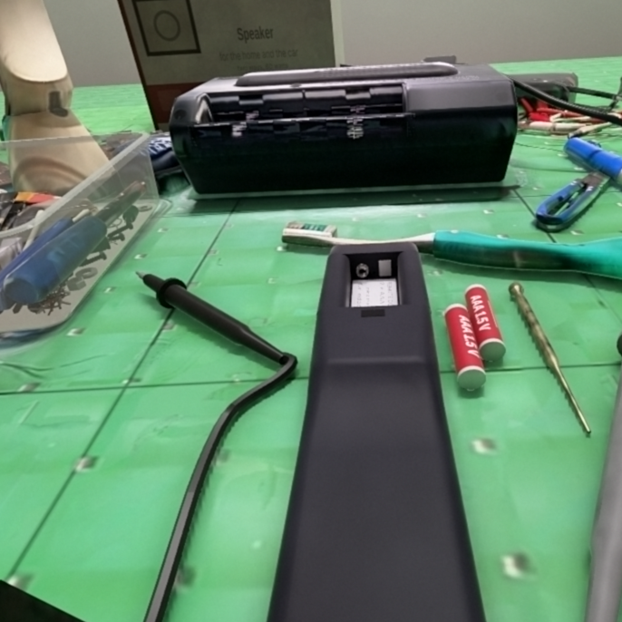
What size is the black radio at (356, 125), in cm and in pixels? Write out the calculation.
True size ≈ 22.9 cm
Endpoints: (169, 133), (518, 119)
Size in the image = √((518 - 169)² + (133 - 119)²) = 349 px
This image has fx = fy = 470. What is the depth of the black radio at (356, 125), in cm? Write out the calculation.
Depth = focal length × true size / size in the image = 470 × 22.9 / 349 = 30.8 cm
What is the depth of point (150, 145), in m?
0.360
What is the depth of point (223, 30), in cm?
47.0
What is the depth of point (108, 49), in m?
0.930
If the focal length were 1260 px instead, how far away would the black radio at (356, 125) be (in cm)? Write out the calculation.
Depth = focal length × true size / size in the image = 1260 × 22.9 / 349 = 82.7 cm
